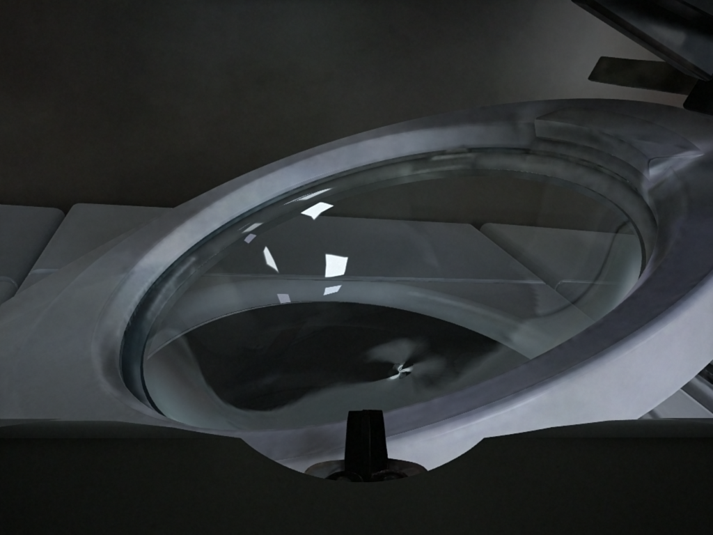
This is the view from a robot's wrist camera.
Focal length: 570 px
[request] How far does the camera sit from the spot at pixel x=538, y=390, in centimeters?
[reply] Roughly 22.7 centimeters from the viewpoint.
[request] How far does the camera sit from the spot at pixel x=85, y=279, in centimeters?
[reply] Roughly 47.9 centimeters from the viewpoint.
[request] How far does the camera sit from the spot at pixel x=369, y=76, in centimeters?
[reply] Roughly 96.4 centimeters from the viewpoint.
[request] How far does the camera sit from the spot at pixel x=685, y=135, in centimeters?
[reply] Roughly 39.9 centimeters from the viewpoint.
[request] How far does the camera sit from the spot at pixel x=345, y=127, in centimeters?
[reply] Roughly 98.7 centimeters from the viewpoint.
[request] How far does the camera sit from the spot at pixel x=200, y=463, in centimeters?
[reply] Roughly 1.7 centimeters from the viewpoint.
